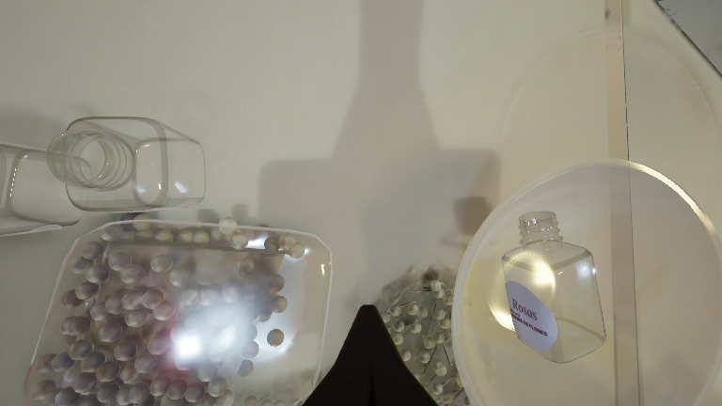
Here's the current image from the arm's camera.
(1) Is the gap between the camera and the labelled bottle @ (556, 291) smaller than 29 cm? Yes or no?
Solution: Yes
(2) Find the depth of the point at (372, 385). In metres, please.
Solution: Maybe 0.065 m.
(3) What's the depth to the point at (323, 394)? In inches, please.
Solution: The point at (323, 394) sits about 2.4 in away.
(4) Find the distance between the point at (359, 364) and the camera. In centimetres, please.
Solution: Approximately 7.2 cm.
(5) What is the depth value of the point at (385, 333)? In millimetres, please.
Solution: Somewhere near 86 mm.
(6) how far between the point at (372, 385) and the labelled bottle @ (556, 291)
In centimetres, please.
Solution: Around 10.0 cm, point to point.
